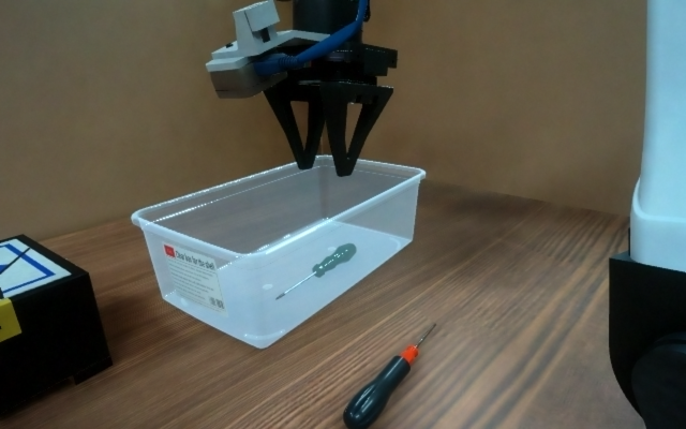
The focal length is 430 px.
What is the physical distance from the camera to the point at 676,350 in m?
0.133

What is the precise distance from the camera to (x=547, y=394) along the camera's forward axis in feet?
1.073

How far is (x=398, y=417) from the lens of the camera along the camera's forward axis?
0.310 metres

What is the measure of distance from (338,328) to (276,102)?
215 millimetres

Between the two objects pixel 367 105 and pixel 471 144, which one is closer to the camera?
pixel 367 105

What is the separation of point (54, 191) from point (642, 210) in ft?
2.337

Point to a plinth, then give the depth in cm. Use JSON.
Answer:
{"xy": [58, 330], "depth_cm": 32.8}

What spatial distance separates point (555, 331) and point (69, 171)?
0.670 metres

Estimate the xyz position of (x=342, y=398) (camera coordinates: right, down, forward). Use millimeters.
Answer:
(0, 140, 328)

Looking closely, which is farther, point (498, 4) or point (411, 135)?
point (411, 135)

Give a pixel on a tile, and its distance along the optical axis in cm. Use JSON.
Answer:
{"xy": [15, 277], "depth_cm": 33.2}

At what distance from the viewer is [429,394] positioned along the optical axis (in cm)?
33.0

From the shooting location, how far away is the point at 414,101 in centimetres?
85.2

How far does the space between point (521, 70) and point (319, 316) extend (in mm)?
538

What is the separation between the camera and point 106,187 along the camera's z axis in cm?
68.0

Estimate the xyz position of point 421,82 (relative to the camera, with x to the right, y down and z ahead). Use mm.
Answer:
(152, -255, 830)

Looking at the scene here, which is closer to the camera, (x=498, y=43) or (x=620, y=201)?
(x=620, y=201)

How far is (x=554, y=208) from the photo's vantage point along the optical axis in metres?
0.704

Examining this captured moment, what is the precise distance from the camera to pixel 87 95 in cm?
63.2
